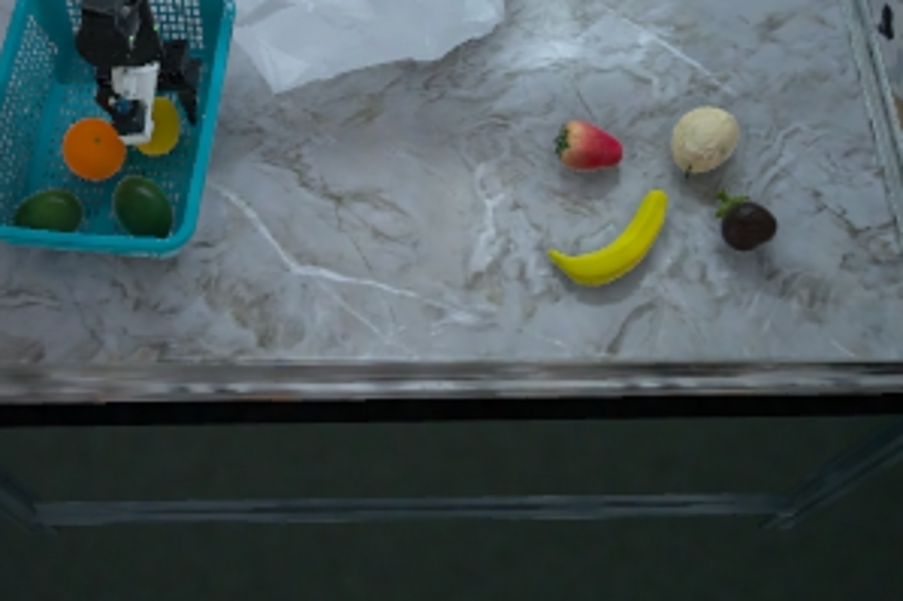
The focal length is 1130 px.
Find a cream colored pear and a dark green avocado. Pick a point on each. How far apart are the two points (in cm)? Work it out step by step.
Cream colored pear: pixel (714, 128), depth ≈ 129.4 cm
Dark green avocado: pixel (158, 218), depth ≈ 127.0 cm
Offset in the image plane ≈ 63.9 cm
Depth offset = 129.4 − 127.0 = 2.4 cm
Straight-line distance = √(offset in the image plane² + depth offset²) = √(63.9² + 2.4²) = 63.9 cm
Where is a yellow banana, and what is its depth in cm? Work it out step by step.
Pixel: (599, 270)
Edge pixels: (565, 274), (663, 216)
Apparent size = √((663 − 565)² + (274 − 216)²) = 114 px
True size ≈ 13.5 cm
Depth = focal length × true size ÷ apparent size = 1130 × 13.5 ÷ 114 = 133.8 cm
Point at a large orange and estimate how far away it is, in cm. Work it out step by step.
Pixel: (83, 152)
Edge pixels: (71, 127), (116, 171)
Apparent size = √((116 − 71)² + (171 − 127)²) = 63 px
True size ≈ 7.3 cm
Depth = focal length × true size ÷ apparent size = 1130 × 7.3 ÷ 63 = 130.9 cm
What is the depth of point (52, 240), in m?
1.198
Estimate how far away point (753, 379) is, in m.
1.233
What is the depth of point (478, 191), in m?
1.332
